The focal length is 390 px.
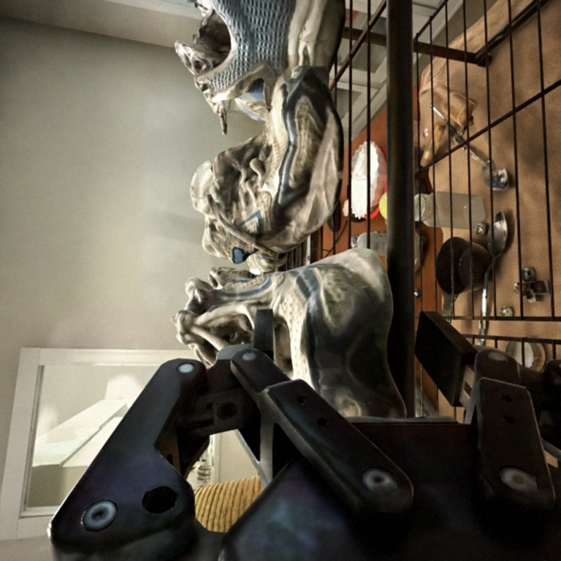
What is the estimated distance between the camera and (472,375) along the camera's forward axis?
0.409ft

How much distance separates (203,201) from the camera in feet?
1.193

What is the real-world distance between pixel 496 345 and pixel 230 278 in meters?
0.251

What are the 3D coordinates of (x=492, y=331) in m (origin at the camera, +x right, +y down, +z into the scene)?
(0.300, 0.072, 0.553)

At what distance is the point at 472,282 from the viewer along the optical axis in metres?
0.392

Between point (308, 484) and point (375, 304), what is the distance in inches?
3.16

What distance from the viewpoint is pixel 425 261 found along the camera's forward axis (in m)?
0.721

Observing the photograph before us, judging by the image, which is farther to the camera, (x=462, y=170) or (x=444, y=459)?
(x=462, y=170)

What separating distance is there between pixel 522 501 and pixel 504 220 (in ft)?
1.781

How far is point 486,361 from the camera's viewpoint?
119 millimetres

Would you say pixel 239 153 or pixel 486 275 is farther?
pixel 486 275

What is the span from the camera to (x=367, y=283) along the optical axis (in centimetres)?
15.8

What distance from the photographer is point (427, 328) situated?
15.6 cm

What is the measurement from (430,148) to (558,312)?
0.337m

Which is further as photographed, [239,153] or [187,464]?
[239,153]

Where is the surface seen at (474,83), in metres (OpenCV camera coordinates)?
(0.299, -0.303, 0.602)

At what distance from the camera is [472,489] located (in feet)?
0.250

